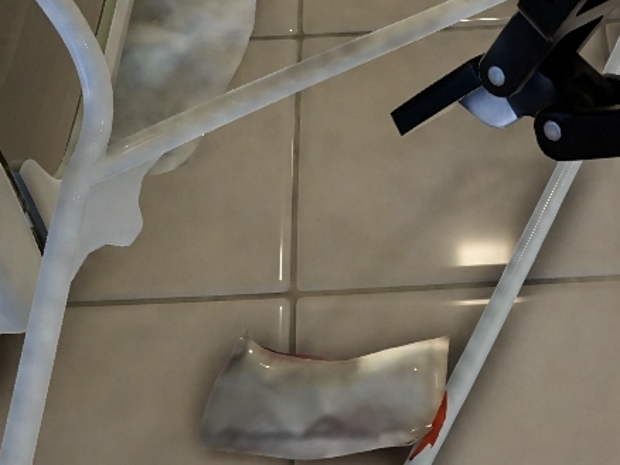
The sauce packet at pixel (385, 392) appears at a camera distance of 35.9cm.
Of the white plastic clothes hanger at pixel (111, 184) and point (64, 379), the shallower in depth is the white plastic clothes hanger at pixel (111, 184).
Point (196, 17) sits 45.3cm from the camera.
